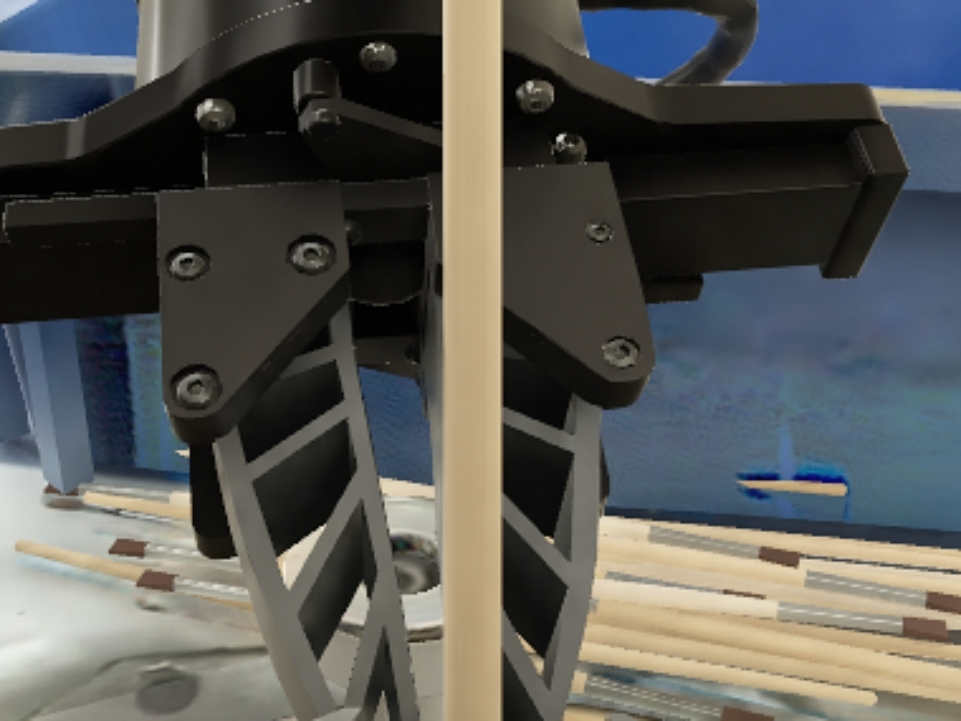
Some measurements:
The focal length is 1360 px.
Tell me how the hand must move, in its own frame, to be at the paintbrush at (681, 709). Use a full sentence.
The fingertips will meet the paintbrush at (681, 709) after a gripper-frame move of 1.7 inches right, 3.4 inches down and 6.9 inches forward.
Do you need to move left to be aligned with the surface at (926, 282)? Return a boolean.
false
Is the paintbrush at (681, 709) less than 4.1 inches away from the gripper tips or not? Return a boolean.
false
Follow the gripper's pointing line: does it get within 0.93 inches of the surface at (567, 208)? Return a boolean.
false
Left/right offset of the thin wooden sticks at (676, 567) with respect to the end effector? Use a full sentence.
Relative to the jaws, the side-to-side position of the thin wooden sticks at (676, 567) is 1.9 inches right.
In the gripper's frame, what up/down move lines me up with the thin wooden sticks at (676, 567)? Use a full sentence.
The up/down offset of the thin wooden sticks at (676, 567) from the tool axis, in the gripper's own frame, is 2.7 inches down.
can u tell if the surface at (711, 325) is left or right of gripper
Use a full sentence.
With the gripper as reference, the surface at (711, 325) sits to the right.
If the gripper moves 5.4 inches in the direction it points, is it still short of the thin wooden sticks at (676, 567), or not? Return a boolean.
true
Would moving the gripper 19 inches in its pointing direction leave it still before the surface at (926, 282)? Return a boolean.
false
